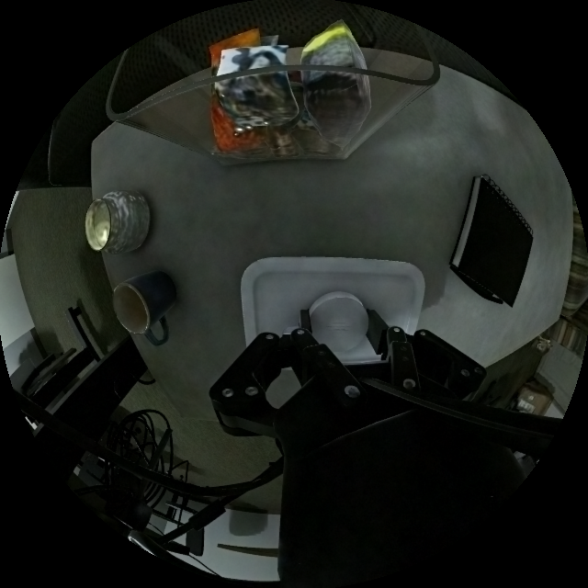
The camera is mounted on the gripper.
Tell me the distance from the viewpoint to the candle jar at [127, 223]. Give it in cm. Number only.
15.9
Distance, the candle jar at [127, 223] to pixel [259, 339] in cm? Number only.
19.5
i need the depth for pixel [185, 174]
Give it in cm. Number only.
18.2
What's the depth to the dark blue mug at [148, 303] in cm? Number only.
17.0
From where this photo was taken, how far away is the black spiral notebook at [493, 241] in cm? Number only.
17.2
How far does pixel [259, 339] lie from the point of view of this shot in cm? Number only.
11.3
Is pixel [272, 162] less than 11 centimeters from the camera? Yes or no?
No
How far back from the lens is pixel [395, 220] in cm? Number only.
19.6
